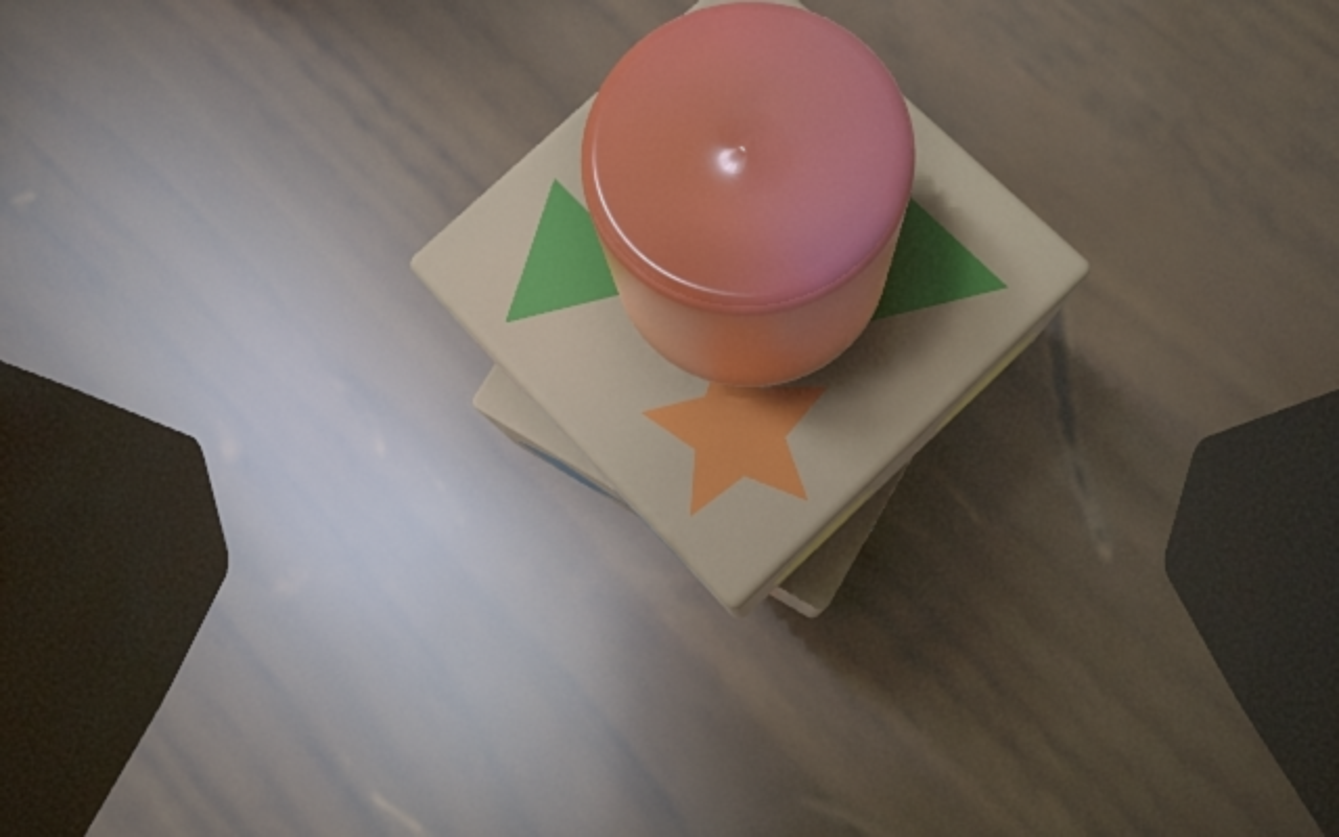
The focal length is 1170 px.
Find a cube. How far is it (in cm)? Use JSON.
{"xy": [517, 262], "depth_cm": 11.9}
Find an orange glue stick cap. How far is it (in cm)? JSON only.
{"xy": [750, 132], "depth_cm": 9.3}
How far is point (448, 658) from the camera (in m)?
0.16
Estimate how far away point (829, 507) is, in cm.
11.1
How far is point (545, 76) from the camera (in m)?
0.18
